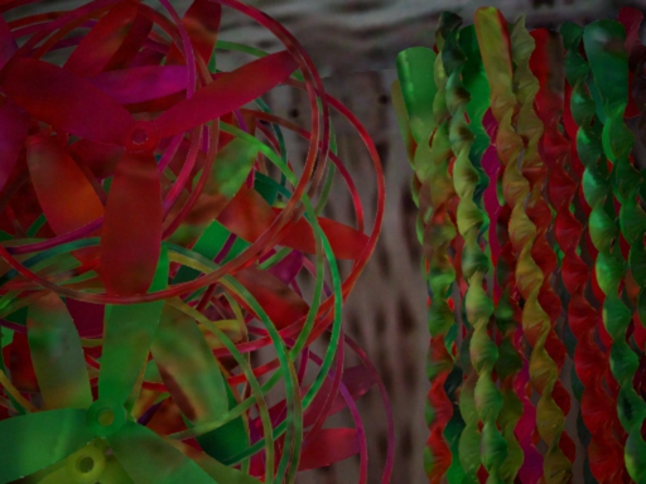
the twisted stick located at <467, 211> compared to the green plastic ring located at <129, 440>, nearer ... green plastic ring
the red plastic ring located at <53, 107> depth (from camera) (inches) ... 22.9
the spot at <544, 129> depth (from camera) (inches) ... 25.7
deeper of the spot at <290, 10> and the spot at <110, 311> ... spot at <290, 10>
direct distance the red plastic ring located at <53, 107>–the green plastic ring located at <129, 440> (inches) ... 5.0
